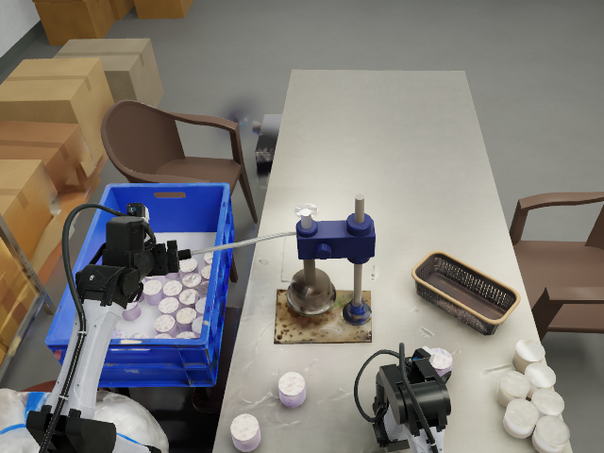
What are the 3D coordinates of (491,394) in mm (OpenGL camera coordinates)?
(451, -399, -1286)

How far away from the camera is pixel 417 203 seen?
181.2 cm

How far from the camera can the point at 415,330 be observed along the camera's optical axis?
1.432m

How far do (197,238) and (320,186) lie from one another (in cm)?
48.2

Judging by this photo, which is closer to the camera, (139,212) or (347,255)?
(139,212)

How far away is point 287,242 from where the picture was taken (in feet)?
5.580

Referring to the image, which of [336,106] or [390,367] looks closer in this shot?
[390,367]

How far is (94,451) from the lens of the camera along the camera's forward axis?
82.6 cm

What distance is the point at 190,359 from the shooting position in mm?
1471

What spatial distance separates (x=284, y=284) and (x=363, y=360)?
334mm

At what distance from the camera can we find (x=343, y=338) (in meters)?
1.419

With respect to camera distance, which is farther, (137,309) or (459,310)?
(137,309)

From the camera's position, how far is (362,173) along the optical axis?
1.943 meters

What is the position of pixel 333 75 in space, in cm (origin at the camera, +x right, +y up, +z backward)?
(14.4, 68.8, -246.8)

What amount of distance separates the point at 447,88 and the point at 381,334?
1.348 metres

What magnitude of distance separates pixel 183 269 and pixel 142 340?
0.407m

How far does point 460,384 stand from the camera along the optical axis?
1309mm
